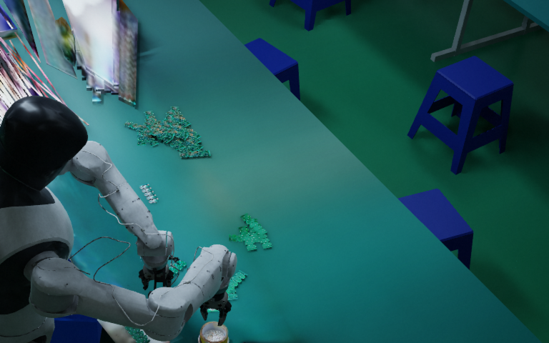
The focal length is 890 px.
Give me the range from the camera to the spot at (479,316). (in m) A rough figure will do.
3.0 m
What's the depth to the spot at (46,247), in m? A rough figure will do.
2.3 m
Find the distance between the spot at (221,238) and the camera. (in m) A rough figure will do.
3.1 m
